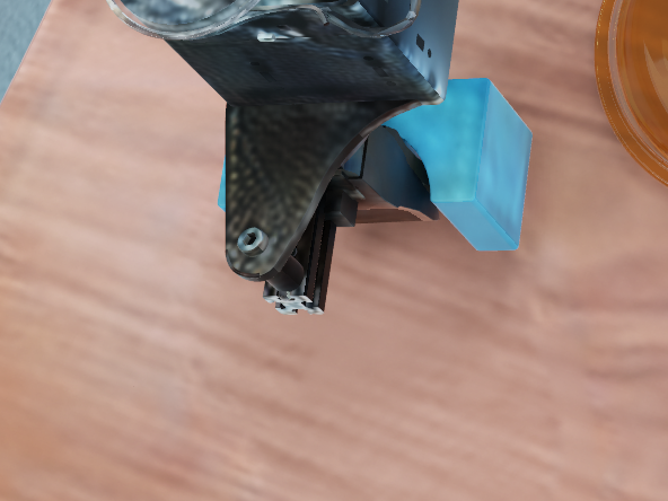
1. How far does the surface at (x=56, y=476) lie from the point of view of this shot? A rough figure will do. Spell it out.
seventy-one centimetres
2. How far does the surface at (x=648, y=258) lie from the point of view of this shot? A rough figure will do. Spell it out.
sixty-seven centimetres
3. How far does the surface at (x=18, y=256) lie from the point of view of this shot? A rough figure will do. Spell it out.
seventy-three centimetres
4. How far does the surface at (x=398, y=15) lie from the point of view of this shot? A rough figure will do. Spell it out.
fifty-eight centimetres
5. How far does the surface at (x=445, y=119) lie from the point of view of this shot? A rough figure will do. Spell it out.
sixty-four centimetres
